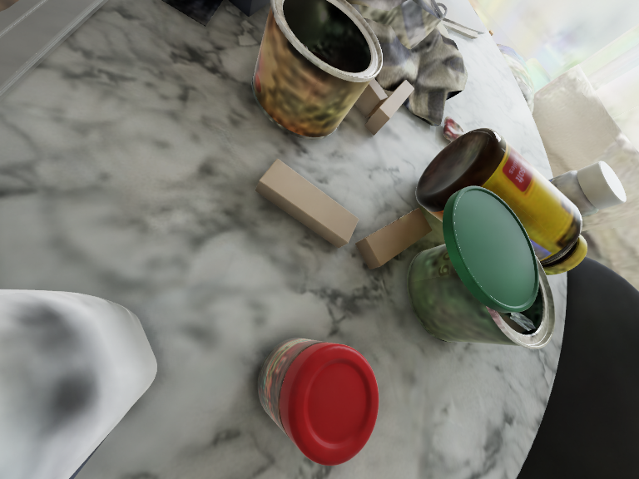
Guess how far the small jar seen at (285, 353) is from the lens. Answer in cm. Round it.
The depth is 13 centimetres.
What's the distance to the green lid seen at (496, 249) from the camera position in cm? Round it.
Somewhere near 16 centimetres.
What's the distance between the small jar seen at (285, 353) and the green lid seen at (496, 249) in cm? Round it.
It comes to 15 centimetres.
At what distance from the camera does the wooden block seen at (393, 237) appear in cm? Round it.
The depth is 20 centimetres.
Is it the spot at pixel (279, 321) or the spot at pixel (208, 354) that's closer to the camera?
Looks like the spot at pixel (208, 354).
